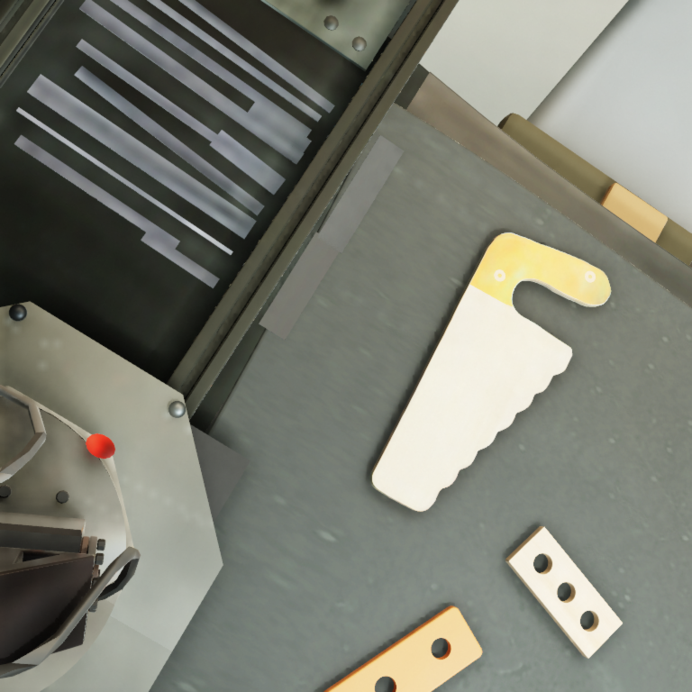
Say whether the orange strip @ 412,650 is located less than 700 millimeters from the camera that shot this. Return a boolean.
true

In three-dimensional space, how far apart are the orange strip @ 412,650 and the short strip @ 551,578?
about 87 millimeters

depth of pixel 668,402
about 572 millimeters

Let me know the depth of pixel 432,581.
about 529 millimeters

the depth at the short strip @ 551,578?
about 537 millimeters

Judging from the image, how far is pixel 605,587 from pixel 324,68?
about 331 millimeters

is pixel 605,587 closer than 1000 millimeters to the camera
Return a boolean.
true

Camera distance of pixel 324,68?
about 550 millimeters

